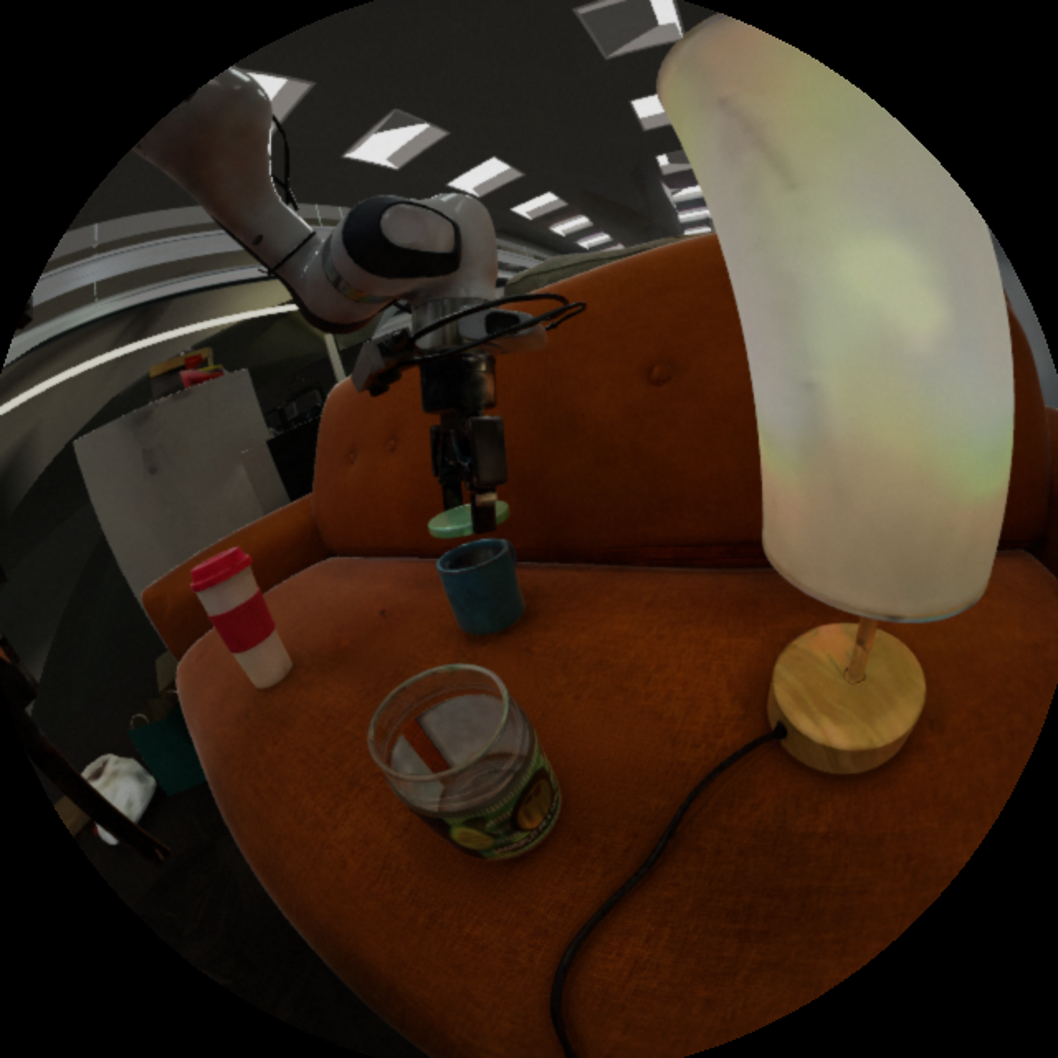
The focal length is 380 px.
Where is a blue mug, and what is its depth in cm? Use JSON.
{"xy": [485, 604], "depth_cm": 38.5}
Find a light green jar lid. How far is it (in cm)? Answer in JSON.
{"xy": [462, 521], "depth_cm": 35.8}
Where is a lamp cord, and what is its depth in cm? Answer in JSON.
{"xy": [708, 779], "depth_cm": 16.5}
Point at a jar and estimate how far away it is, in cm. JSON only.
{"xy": [496, 791], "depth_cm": 14.4}
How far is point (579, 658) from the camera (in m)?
0.33
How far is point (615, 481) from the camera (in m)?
0.44
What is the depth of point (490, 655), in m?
0.37
